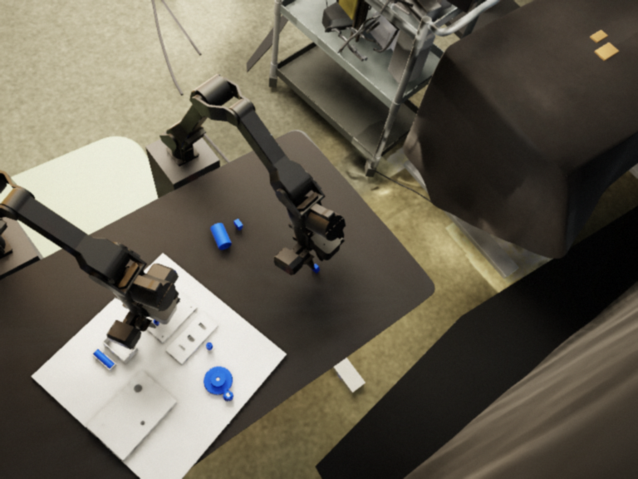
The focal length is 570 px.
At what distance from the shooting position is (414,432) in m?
2.08

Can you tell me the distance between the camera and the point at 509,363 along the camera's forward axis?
2.24m

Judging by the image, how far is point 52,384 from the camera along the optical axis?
1.21m

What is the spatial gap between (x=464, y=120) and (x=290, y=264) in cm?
100.8

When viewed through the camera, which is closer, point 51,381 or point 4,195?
point 51,381

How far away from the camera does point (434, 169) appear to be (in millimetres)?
2229

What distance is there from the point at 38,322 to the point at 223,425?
47.3 cm

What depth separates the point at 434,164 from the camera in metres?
2.21

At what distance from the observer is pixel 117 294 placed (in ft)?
3.64

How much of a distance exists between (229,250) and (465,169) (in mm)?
1048

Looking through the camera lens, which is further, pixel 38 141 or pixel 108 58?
pixel 108 58

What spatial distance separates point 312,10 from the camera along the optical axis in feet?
7.68

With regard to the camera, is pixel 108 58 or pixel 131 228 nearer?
pixel 131 228

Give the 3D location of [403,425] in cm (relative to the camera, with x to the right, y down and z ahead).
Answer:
(30.6, 67.5, 208.3)

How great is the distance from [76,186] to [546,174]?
1.56 meters

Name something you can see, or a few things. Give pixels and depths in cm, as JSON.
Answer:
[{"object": "large dark grey block", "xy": [495, 166], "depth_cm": 193.5}, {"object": "blue thick cylinder", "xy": [222, 234], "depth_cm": 138.4}]

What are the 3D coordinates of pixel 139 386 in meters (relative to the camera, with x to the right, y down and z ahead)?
(-0.385, 0.314, 1.226)

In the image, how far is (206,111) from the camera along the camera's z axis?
1.15 metres
